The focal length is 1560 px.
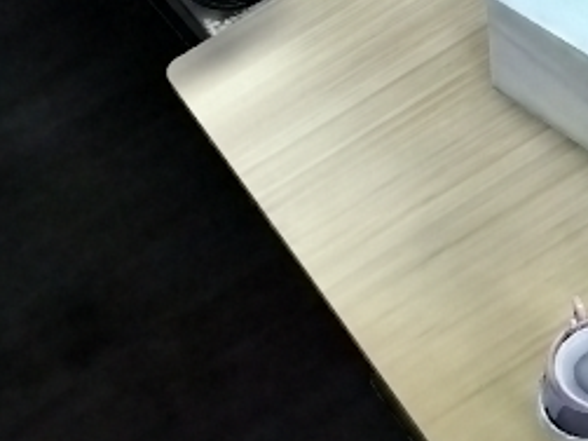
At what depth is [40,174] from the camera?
2733 millimetres

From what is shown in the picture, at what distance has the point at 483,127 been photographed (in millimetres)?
1559

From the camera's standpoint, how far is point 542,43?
143.4 cm

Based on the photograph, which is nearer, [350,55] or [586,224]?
[586,224]

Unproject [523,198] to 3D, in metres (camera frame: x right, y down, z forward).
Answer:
(0.218, -0.021, 1.517)

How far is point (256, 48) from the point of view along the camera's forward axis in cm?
164.4

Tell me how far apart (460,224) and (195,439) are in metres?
1.05

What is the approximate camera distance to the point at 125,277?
8.571ft

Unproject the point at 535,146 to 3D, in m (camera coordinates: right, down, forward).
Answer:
(0.232, -0.072, 1.541)

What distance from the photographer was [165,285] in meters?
2.60

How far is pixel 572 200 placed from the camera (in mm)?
1508

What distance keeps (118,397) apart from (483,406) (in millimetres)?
1184

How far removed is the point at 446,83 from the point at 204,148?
1160 mm

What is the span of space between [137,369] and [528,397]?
3.948ft

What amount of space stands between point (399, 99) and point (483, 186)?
0.13 meters

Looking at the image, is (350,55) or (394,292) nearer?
(394,292)

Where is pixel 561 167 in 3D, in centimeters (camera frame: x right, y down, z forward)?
(25.4, -5.1, 152.6)

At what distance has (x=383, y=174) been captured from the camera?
1.55 meters

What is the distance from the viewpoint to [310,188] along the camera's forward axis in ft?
5.10

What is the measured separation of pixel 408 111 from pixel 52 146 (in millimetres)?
1296
